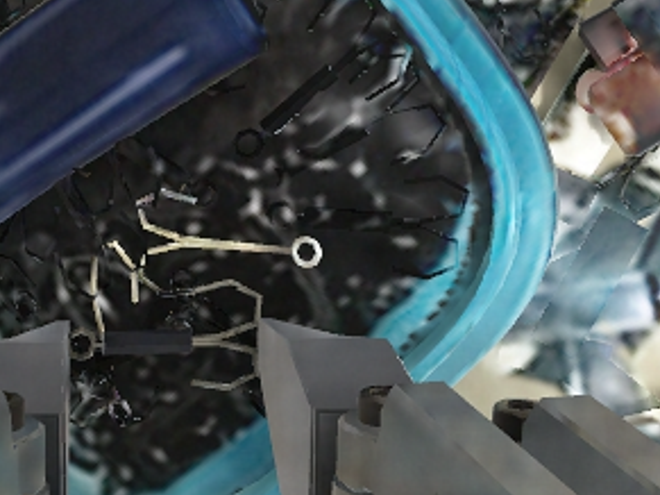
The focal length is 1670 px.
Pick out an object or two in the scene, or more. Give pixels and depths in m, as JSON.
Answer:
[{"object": "small hook", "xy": [173, 339], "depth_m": 0.225}]

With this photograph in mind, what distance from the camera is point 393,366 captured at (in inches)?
7.48

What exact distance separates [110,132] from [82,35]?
14 mm

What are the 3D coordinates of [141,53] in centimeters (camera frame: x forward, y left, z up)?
(22.6, 2.6, 2.6)

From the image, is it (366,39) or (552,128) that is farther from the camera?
(552,128)

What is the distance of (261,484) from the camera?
0.256 metres

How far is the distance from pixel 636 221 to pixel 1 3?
12.1 centimetres

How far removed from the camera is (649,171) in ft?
0.966

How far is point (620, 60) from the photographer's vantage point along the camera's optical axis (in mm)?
275

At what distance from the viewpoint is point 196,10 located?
0.222 metres

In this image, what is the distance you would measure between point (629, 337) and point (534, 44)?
5.5 centimetres

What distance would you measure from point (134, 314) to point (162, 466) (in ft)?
0.081

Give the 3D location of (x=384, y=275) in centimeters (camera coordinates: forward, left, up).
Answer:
(24.0, -0.8, -0.4)

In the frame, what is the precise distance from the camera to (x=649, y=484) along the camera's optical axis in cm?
13.5

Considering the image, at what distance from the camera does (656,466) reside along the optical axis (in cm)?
13.9

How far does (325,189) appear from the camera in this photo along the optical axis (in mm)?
235

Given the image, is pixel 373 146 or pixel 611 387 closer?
pixel 373 146
